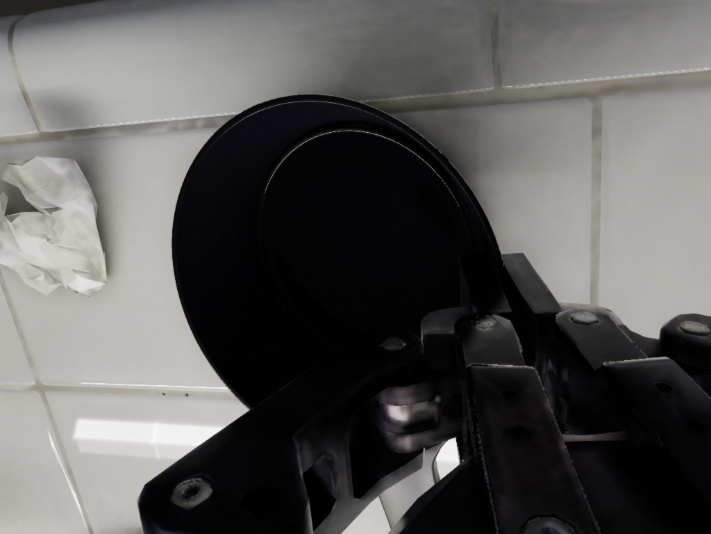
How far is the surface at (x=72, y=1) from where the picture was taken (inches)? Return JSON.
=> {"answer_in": 47.0}
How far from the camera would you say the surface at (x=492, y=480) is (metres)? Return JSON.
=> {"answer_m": 0.077}
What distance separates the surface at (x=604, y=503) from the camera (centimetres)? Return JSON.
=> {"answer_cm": 8.2}
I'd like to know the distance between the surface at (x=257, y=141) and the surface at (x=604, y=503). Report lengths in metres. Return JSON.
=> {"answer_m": 0.123}
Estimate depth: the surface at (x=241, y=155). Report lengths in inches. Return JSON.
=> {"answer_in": 6.7}
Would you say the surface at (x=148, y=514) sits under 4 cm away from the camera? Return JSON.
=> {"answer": false}
